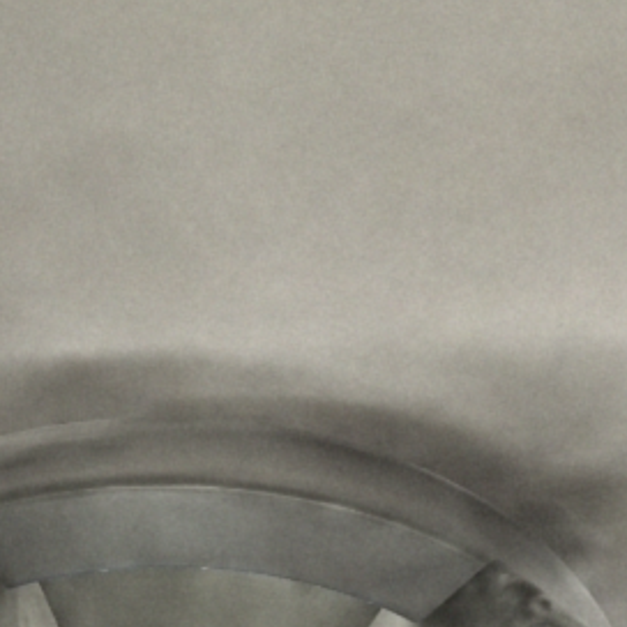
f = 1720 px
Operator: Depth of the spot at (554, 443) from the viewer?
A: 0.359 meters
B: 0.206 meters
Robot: B: 0.206 meters
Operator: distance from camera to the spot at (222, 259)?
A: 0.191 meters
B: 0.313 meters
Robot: A: 0.191 meters
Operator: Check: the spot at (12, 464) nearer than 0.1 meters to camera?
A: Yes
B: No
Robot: B: No
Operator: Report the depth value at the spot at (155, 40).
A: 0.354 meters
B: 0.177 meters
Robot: B: 0.177 meters
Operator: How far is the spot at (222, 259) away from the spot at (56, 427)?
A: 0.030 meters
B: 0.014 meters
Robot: A: 0.030 meters
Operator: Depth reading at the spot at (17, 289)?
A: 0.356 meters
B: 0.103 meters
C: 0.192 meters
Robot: C: 0.192 meters
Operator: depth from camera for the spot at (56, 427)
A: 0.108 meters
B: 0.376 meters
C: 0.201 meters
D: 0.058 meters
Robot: C: 0.201 meters
